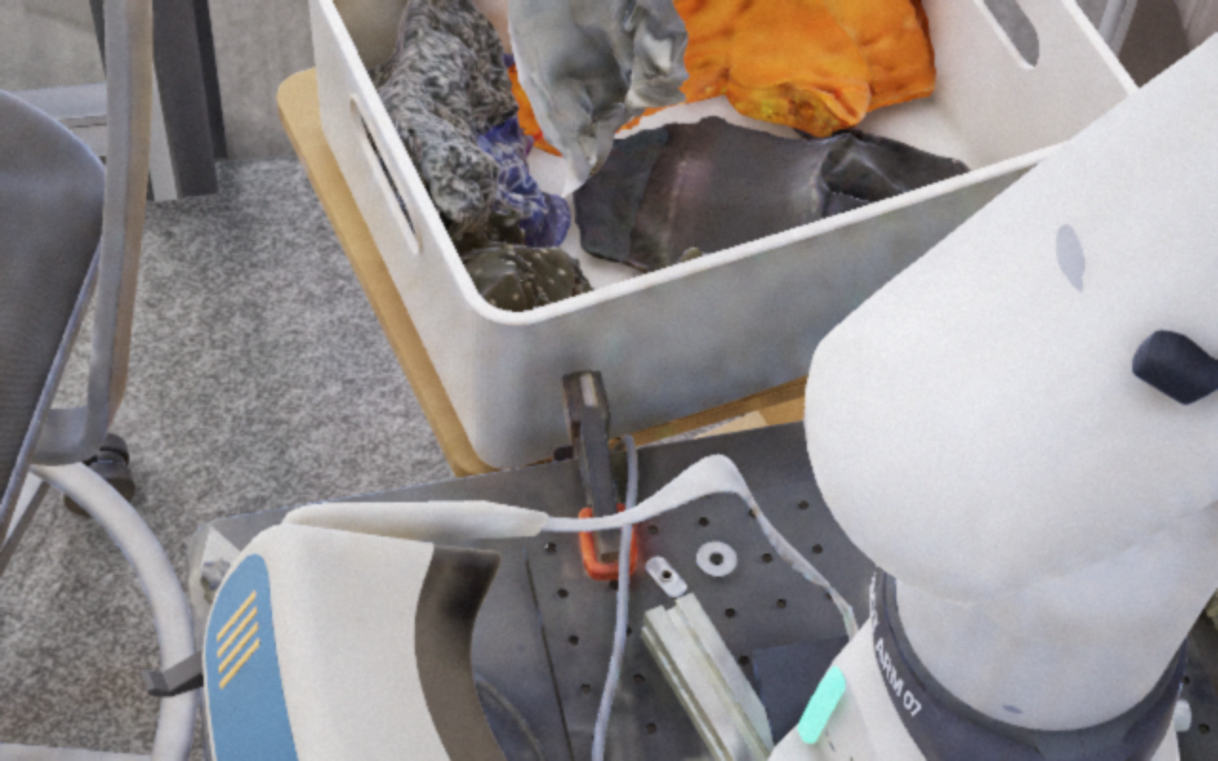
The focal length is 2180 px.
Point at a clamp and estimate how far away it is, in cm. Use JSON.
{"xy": [579, 387], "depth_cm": 106.5}
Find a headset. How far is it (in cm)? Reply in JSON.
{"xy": [391, 636], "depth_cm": 81.4}
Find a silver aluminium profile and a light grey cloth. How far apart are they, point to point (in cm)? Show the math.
Silver aluminium profile: pixel (741, 716), depth: about 99.0 cm
Light grey cloth: pixel (594, 52), depth: about 100.5 cm
Offset across the image: about 31.1 cm
Depth offset = 100.5 - 99.0 = 1.5 cm
Straight-line distance = sqrt(offset across the image^2 + depth offset^2) = sqrt(31.1^2 + 1.5^2) = 31.1 cm
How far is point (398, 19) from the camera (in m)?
1.26
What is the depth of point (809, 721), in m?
0.94
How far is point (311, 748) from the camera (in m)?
0.77
